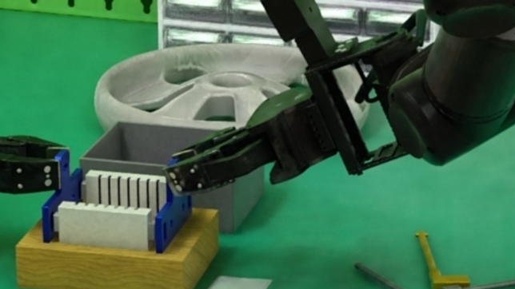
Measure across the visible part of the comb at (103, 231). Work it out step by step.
Physical span ≈ 3.5 cm
Endpoints: (102, 246), (106, 207)
Apparent span = √((106 - 102)² + (246 - 207)²) = 39 px
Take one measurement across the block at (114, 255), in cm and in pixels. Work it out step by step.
Physical span ≈ 18.1 cm
Endpoints: (15, 255), (215, 255)
Apparent span = 215 - 15 = 200 px
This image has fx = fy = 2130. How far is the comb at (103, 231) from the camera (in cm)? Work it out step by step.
Distance from the camera = focal length × physical span / apparent span = 2130 × 3.5 / 39 = 191.2 cm
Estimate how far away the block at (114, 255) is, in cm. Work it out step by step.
Distance from the camera = focal length × physical span / apparent span = 2130 × 18.1 / 200 = 192.8 cm
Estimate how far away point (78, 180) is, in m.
1.92
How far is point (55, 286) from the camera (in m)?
1.85
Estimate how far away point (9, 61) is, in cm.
247.9
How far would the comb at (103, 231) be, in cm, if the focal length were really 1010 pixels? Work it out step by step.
Distance from the camera = focal length × physical span / apparent span = 1010 × 3.5 / 39 = 90.6 cm
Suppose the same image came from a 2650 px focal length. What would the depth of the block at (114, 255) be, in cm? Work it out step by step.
Distance from the camera = focal length × physical span / apparent span = 2650 × 18.1 / 200 = 239.8 cm
